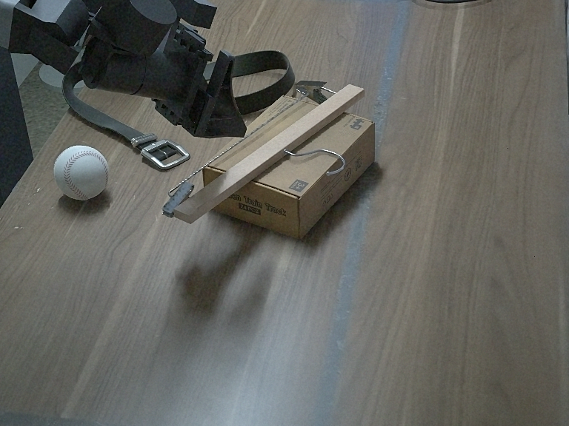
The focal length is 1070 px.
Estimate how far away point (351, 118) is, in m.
1.419
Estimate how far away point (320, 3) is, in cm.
185.8
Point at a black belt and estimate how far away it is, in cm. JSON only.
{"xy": [69, 82], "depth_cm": 162.9}
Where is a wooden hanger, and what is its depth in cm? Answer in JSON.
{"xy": [326, 111], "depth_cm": 141.0}
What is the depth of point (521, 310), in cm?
120.1
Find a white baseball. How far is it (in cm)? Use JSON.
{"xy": [90, 173], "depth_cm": 136.7}
